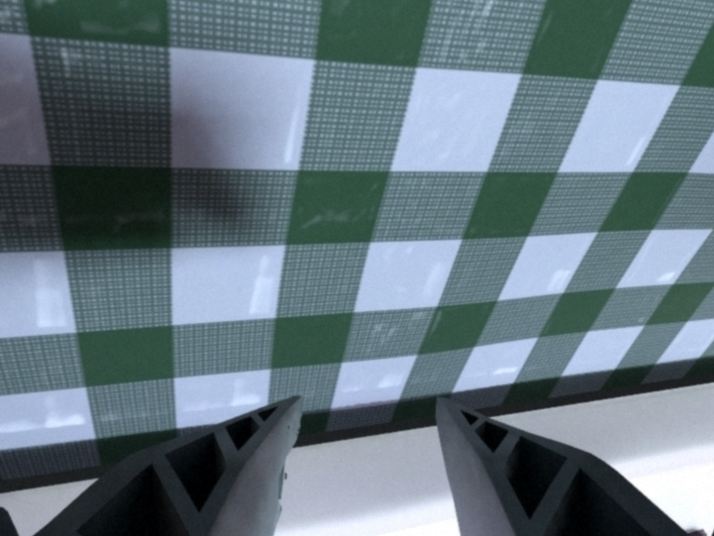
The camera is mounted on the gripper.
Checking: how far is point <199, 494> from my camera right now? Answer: 0.087 meters
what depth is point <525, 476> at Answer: 0.087 meters
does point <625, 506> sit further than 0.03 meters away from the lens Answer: yes
